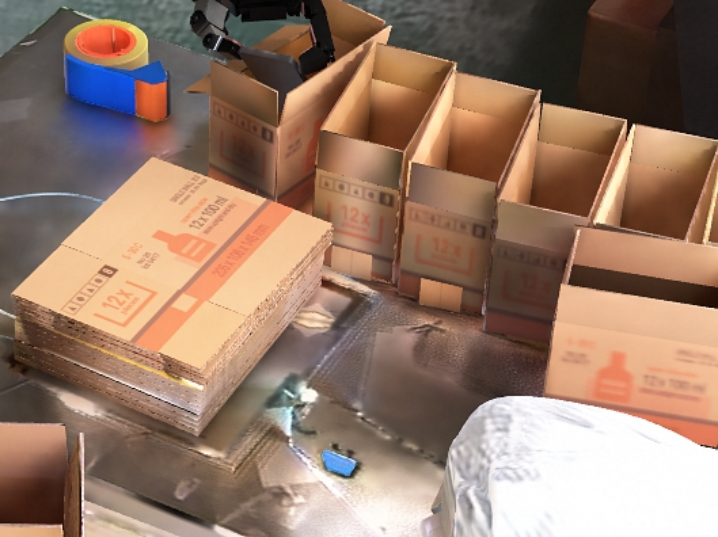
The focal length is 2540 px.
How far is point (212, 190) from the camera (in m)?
3.087
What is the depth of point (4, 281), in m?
3.078
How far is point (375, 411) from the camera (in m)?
2.948
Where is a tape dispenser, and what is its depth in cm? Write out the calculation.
Pixel: (118, 50)
Endpoints: (63, 50), (170, 80)
Span in the image = sqrt((170 - 63)^2 + (80 - 50)^2) = 111 px
Physical span: about 15.1 cm
Distance = focal length * physical span / span in the image = 2540 * 15.1 / 111 = 345.5 cm
